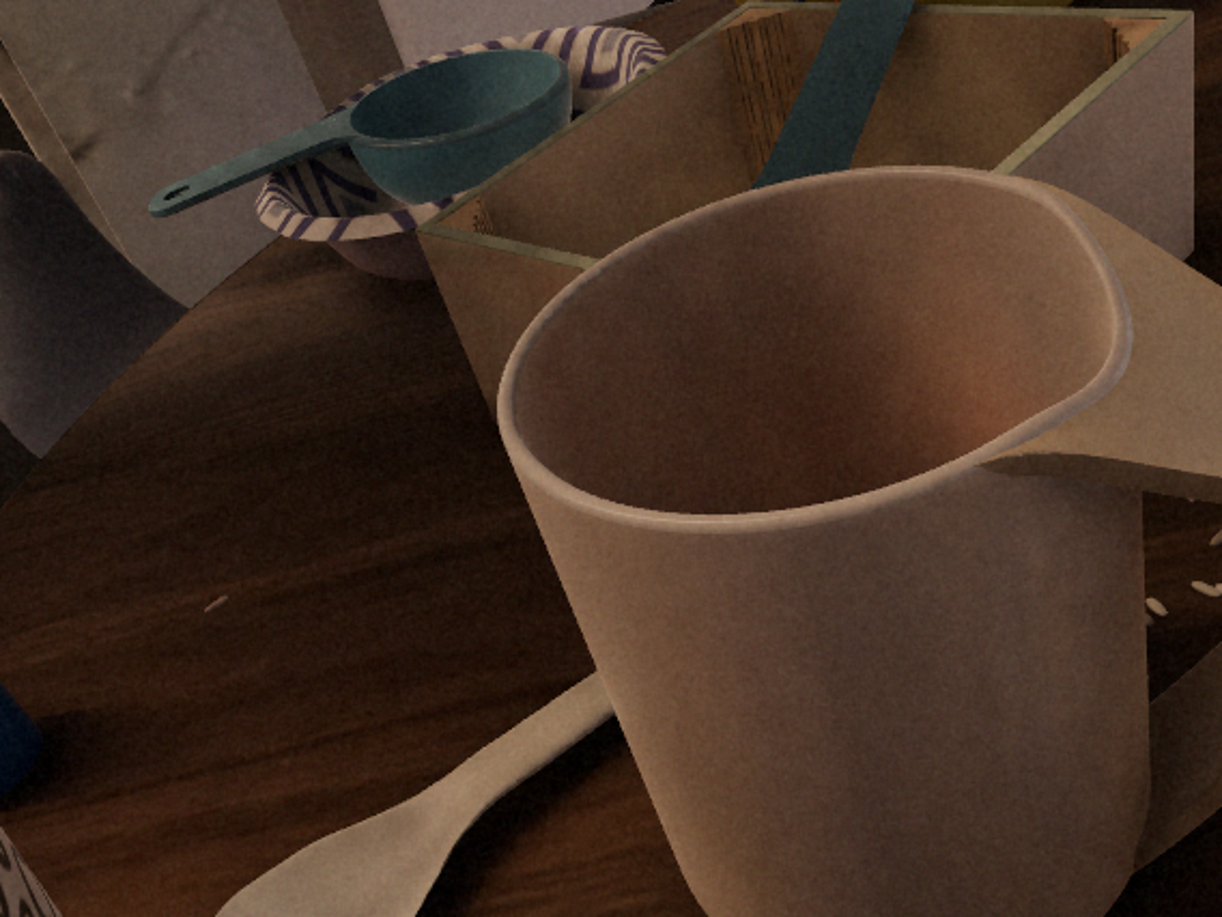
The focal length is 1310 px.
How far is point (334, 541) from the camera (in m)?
0.346
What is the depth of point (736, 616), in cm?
14.7
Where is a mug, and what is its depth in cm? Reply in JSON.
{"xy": [769, 610], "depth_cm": 14.5}
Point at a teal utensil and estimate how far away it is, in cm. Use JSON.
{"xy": [876, 22], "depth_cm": 33.6}
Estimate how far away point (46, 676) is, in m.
0.338
